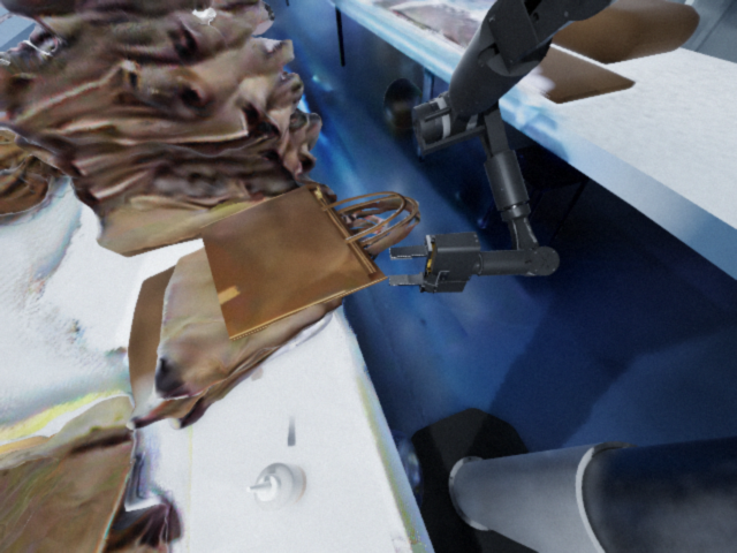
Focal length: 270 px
- Which one's nearer, the brown bag at (244,256) or the squeeze bottle at (283,477)?
= squeeze bottle
- I need to know which of the spot at pixel (240,168) and the spot at pixel (86,436) is farther from the camera.
= spot at pixel (240,168)
- In terms of distance from the camera, by what margin does the spot at pixel (260,51) exceed the spot at pixel (633,463)? (Unit: m) Digits only.
= 0.409
- Check whether the spot at pixel (159,175) lies at a greater depth than the spot at pixel (435,122).
= Yes
- Camera distance of the spot at pixel (665,480)? (Unit: m) Digits only.
= 0.284
- How far apart, point to point, are the spot at pixel (86,436) and the squeeze bottle at (283,477)? (Unit: m) Digits only.
= 0.369
